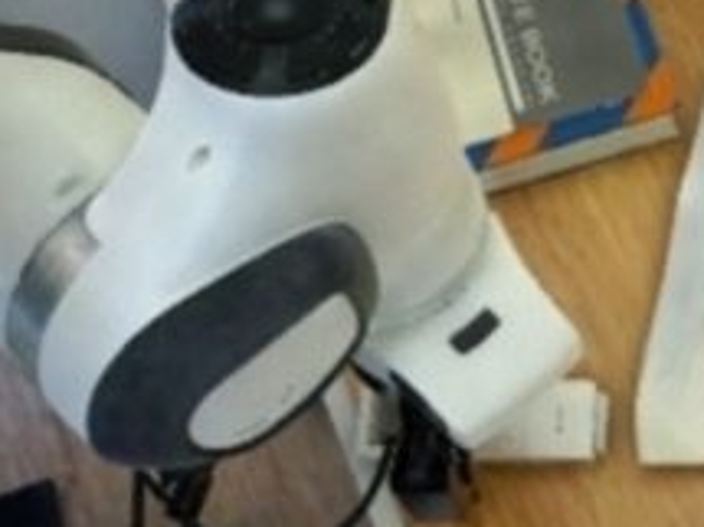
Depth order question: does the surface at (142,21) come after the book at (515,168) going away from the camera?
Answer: Yes
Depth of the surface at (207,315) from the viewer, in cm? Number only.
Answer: 46.1
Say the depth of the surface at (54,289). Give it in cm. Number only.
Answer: 47.4
